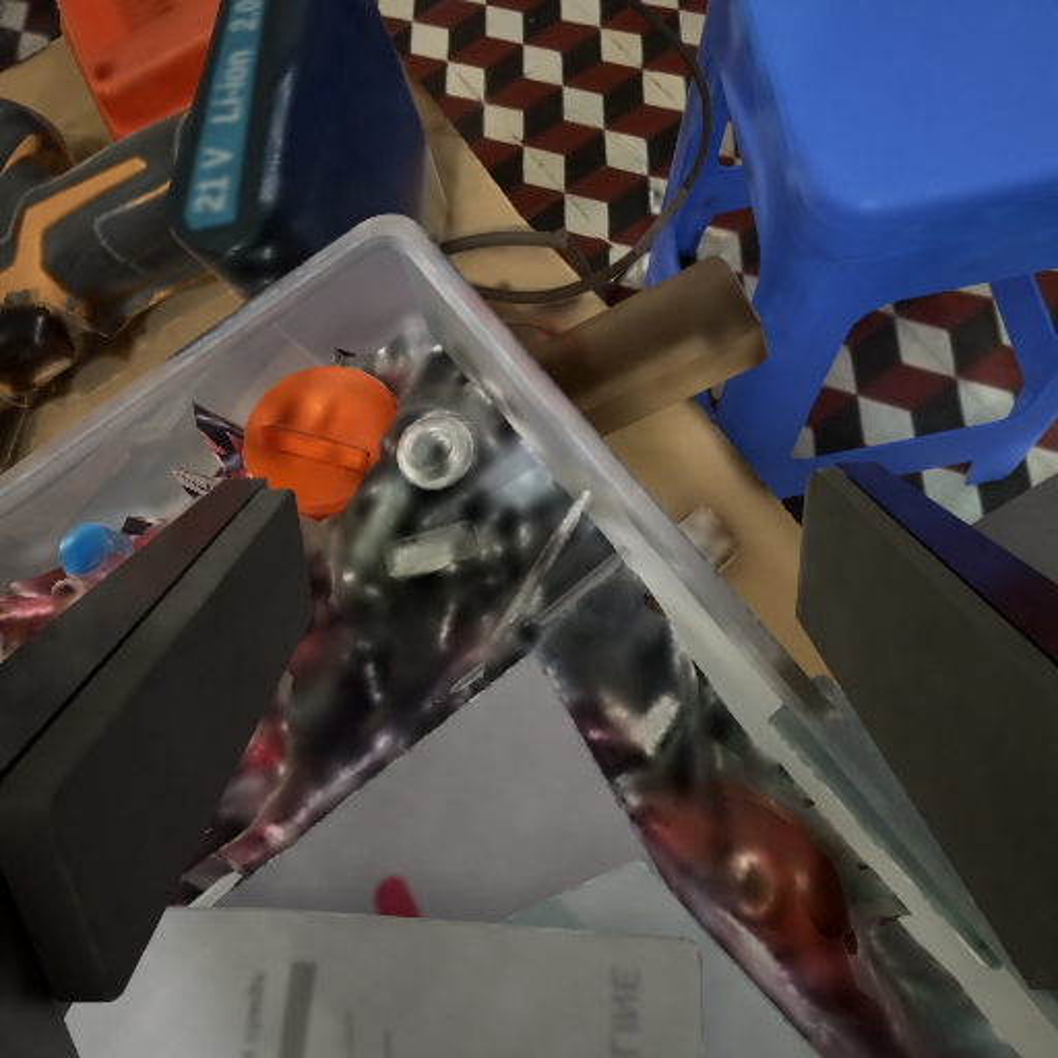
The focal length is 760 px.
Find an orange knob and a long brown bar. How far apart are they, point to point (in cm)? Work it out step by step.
Orange knob: pixel (302, 449), depth ~ 13.1 cm
Long brown bar: pixel (598, 360), depth ~ 18.8 cm
Gap in the image plane ~ 6.2 cm
Depth gap = 18.8 - 13.1 = 5.7 cm
Distance = sqrt(gap in the image plane**2 + depth gap**2) = sqrt(6.2**2 + 5.7**2) = 8.4 cm
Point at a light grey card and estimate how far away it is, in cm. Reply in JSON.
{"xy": [499, 825], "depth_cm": 10.5}
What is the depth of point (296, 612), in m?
0.073
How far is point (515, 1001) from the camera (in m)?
0.096
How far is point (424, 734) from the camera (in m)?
0.110
